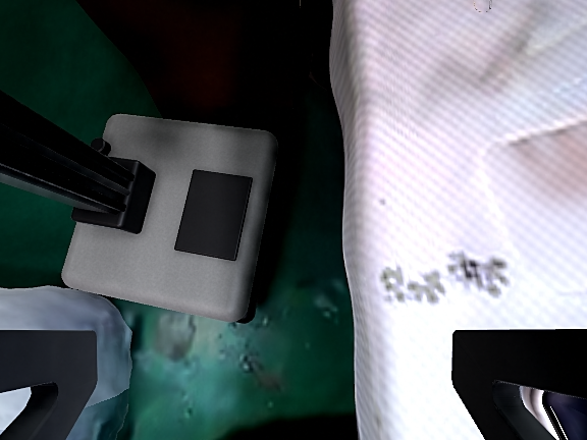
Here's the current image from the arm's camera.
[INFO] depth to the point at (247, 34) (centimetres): 66.5
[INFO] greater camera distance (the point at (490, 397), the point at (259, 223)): point at (259, 223)
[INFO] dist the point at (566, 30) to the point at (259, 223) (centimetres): 59.9
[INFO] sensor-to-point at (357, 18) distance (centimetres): 22.9
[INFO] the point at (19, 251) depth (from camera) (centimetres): 94.2
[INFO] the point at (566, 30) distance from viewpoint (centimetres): 21.4
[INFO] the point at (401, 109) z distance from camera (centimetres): 20.9
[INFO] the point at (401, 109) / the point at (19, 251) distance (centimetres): 119.9
